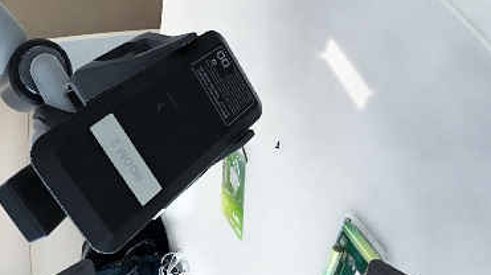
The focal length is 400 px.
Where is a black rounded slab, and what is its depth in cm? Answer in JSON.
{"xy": [80, 160], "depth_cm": 15.4}
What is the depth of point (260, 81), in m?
0.39
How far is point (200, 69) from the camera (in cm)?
19.8
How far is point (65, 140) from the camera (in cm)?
15.2
